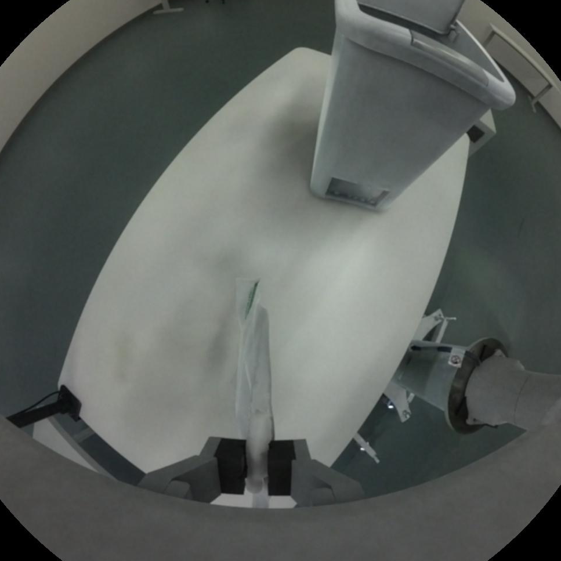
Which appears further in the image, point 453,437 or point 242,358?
point 453,437

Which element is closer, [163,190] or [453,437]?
[163,190]

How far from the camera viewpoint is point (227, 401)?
0.38m

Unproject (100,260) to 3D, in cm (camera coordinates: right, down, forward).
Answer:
(-107.5, -12.1, 115.6)

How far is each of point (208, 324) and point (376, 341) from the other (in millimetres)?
297

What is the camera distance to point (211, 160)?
438 millimetres

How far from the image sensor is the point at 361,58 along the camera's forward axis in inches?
5.31

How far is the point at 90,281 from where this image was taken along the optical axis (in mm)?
1137

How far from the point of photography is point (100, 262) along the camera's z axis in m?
1.15

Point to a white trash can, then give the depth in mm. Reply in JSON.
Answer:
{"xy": [434, 89], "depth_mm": 137}

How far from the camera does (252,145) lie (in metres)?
0.44

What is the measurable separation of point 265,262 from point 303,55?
0.66 m

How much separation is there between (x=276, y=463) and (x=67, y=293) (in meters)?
1.73

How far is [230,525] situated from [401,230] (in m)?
0.49

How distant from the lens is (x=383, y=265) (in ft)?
1.37

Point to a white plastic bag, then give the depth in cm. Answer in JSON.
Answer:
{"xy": [250, 369], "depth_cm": 9.5}

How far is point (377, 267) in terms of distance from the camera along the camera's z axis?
1.364ft

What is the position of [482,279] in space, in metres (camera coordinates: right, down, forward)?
(1.329, -0.008, 1.198)

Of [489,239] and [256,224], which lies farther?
[489,239]
